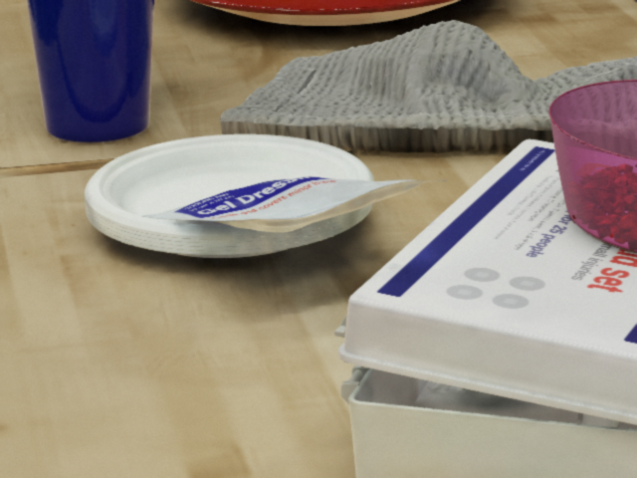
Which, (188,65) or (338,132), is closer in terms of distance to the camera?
(338,132)

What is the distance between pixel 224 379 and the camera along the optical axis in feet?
3.538

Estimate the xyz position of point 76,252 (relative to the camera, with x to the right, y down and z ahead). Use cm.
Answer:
(-12.8, 0.7, 124.0)

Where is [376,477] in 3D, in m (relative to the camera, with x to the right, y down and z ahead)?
(0.024, 0.098, 0.962)

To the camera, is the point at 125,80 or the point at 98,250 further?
the point at 125,80

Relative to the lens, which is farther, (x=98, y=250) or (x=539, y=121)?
(x=539, y=121)

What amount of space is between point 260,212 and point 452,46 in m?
0.284

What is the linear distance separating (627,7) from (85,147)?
465 mm

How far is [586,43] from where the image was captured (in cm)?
159.4

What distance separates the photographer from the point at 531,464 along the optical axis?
938 mm

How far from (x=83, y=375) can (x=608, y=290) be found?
0.262 metres

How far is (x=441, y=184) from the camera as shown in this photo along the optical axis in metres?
1.327

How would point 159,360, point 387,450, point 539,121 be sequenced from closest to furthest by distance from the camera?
point 387,450 → point 159,360 → point 539,121

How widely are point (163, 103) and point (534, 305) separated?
1.915ft

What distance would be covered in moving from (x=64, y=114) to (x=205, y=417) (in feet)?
1.355

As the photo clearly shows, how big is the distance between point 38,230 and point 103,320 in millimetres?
139

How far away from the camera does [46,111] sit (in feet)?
4.665

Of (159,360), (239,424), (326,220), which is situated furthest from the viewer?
(326,220)

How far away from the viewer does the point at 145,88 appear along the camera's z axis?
1.420 metres

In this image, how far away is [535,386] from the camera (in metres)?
0.925

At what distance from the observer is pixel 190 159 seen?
131.7 cm

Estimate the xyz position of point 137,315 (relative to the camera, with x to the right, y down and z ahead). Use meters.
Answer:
(-0.089, 0.037, 1.155)

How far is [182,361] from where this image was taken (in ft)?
3.606
